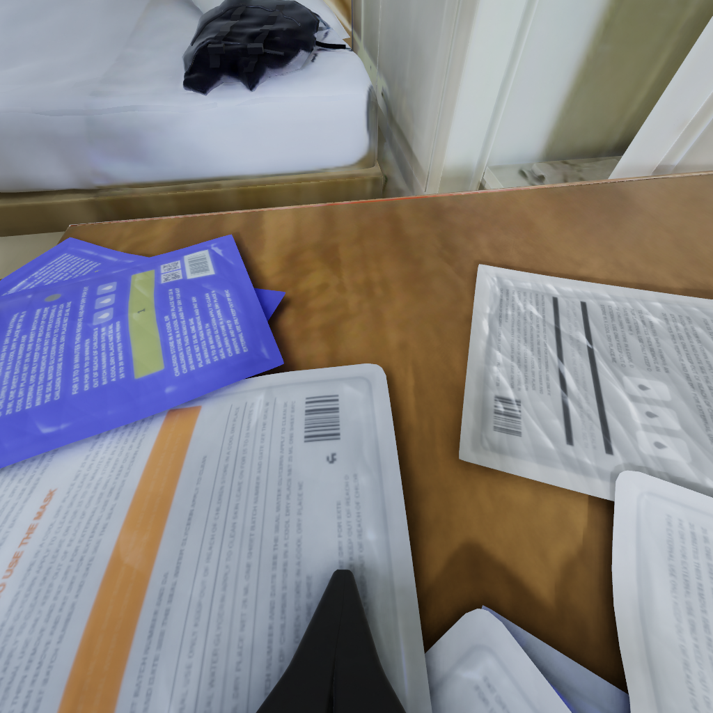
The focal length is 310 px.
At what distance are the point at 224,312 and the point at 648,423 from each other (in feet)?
0.636

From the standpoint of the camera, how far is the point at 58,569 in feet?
0.308

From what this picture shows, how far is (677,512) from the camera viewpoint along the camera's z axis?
0.107 metres

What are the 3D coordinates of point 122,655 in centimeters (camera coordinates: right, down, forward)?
(-6.0, 7.7, 8.1)

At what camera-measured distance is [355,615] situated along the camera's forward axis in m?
0.064

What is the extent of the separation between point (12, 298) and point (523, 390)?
10.62 inches

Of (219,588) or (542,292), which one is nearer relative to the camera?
(219,588)

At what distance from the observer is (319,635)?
0.058 m

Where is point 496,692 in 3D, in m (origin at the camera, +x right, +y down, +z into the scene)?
(0.037, 0.089, 0.082)

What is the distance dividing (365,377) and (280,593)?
0.246 feet

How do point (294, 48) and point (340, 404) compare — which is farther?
point (294, 48)

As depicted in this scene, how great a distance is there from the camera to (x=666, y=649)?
3.39 inches

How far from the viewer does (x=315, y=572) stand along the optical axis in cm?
8.9

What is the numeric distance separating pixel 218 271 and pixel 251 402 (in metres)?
0.092

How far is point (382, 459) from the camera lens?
108 mm

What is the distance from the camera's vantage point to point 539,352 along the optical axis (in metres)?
0.152

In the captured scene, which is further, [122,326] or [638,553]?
[122,326]
